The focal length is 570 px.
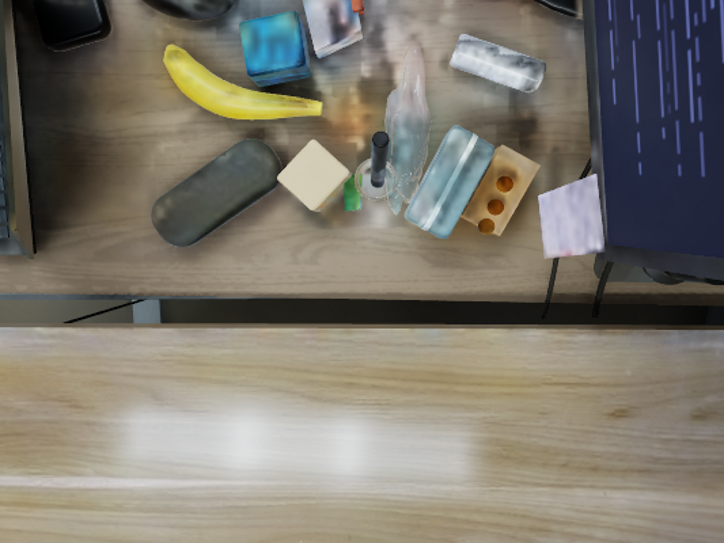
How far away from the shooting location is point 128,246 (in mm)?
660

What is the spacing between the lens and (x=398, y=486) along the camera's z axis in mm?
606

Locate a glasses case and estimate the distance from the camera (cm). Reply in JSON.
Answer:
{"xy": [228, 198], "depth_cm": 61.4}

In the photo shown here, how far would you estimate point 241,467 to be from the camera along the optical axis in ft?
2.011

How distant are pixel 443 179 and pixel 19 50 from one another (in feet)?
1.643

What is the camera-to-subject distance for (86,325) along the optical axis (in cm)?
62.3

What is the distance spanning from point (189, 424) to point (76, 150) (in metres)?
0.337

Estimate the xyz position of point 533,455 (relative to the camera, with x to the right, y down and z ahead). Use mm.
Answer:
(178, 192, 596)

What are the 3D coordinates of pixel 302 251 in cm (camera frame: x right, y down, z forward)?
(-6.8, -2.2, 65.0)

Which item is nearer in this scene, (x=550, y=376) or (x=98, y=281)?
(x=550, y=376)

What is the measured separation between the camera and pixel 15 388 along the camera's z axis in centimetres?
61.8

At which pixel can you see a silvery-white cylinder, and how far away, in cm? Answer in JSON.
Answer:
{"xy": [501, 59], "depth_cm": 58.4}

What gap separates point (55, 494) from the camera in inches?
24.68

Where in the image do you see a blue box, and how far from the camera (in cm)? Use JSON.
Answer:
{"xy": [284, 44], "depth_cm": 57.8}

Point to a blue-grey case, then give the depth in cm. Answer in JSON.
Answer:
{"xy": [443, 193], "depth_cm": 56.2}

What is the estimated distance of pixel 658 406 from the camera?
58.4 cm

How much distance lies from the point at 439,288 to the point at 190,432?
1.028ft

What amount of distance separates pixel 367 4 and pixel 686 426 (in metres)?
0.556

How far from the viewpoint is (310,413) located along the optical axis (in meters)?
0.604

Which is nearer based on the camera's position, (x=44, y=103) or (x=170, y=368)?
(x=170, y=368)
